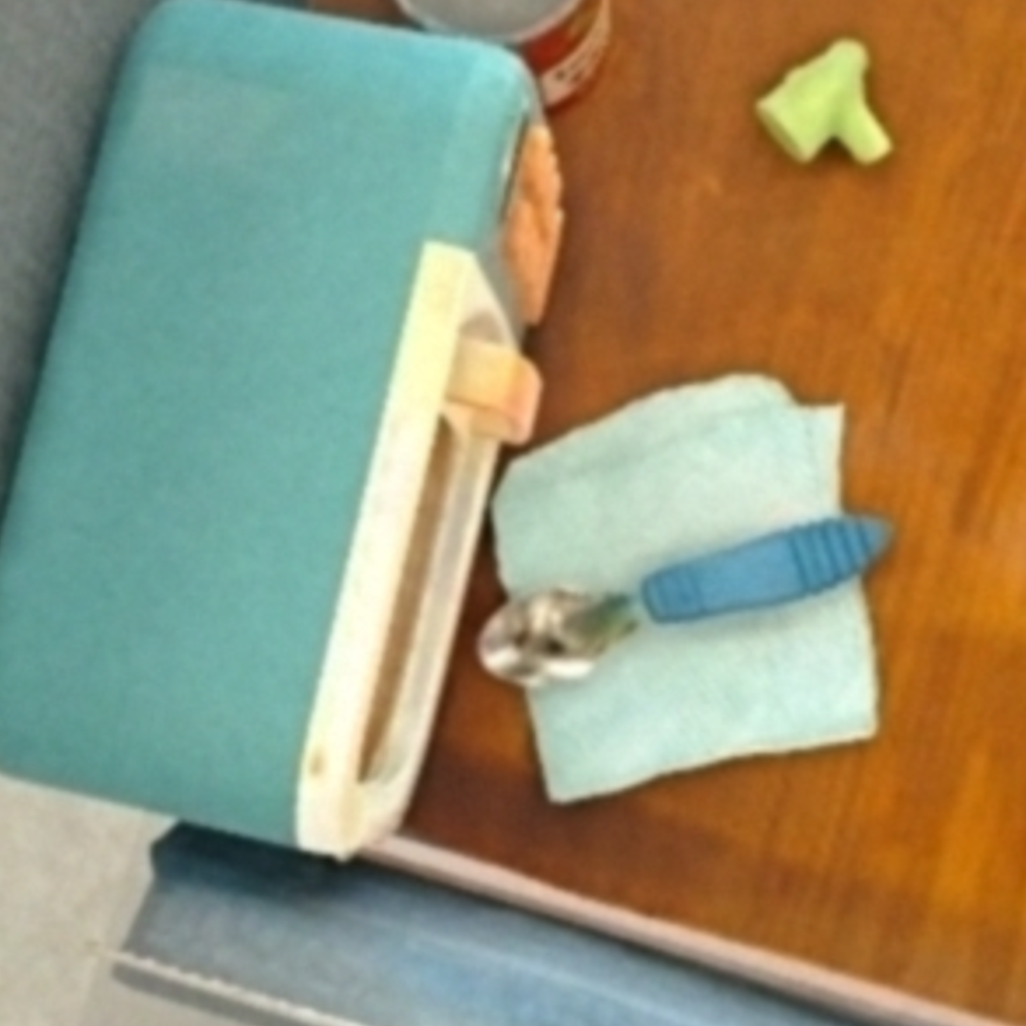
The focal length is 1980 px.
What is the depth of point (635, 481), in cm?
63.6
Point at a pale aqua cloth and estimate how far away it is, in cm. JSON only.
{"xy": [579, 534], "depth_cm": 63.5}
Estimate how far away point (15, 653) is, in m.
0.494
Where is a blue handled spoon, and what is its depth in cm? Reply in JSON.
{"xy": [544, 656], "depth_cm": 62.8}
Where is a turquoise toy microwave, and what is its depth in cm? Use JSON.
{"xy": [369, 337], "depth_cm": 49.7}
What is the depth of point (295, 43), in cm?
51.5
